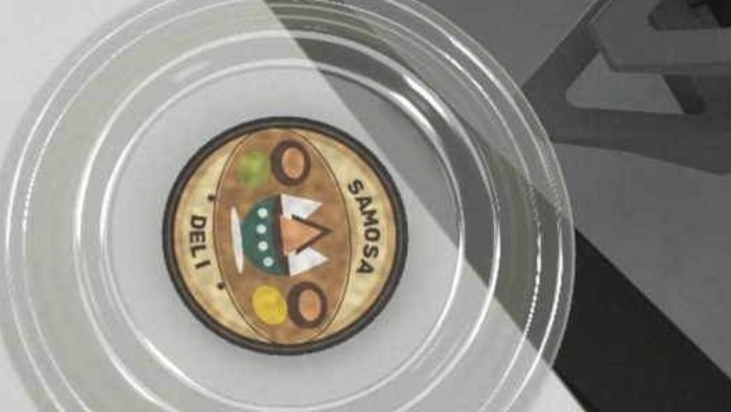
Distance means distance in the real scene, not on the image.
### Can you estimate how far point (289, 355) is from point (286, 230)? Use a full sentence.
The segment joining point (286, 230) and point (289, 355) has a length of 3.3 cm.

### How far is point (678, 322) from where the picture was taken? Tell me briefly.
In camera coordinates, point (678, 322) has a depth of 137.9 cm.

### How much depth separates point (286, 230) from point (566, 366)? Tell me briefly.
The range offset of point (566, 366) beyond point (286, 230) is 72.2 cm.

